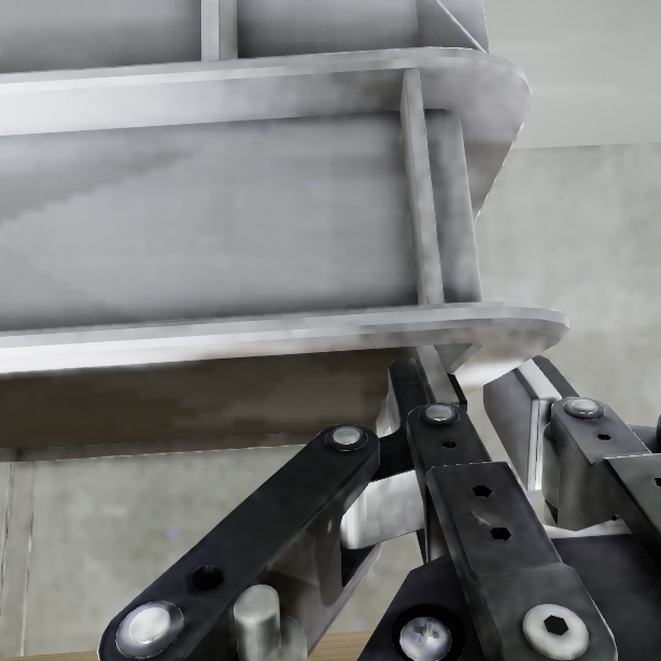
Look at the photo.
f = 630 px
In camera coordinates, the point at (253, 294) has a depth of 10 cm.
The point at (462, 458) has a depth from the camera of 11 cm.
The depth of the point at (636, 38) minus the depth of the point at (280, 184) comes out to 43 cm.
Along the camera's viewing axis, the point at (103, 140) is 11 cm out.
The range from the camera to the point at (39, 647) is 65 cm.
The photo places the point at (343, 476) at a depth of 11 cm.
